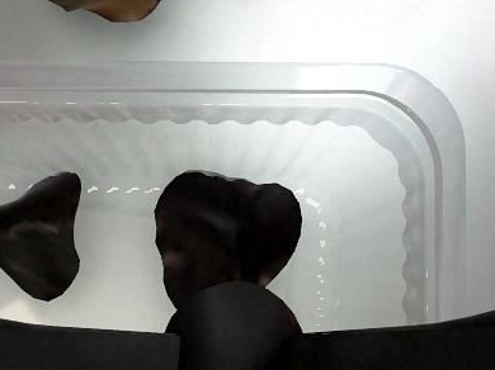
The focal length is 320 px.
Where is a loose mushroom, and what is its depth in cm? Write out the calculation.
Location: (47, 266)
Opposite edges: (31, 187), (31, 296)
Size in the image = 296 − 187 = 109 px
Physical size ≈ 3.4 cm
Depth = focal length × physical size ÷ size in the image = 320 × 3.4 ÷ 109 = 10.0 cm
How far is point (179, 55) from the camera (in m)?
0.109
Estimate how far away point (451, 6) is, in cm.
11.0
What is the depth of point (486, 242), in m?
0.108
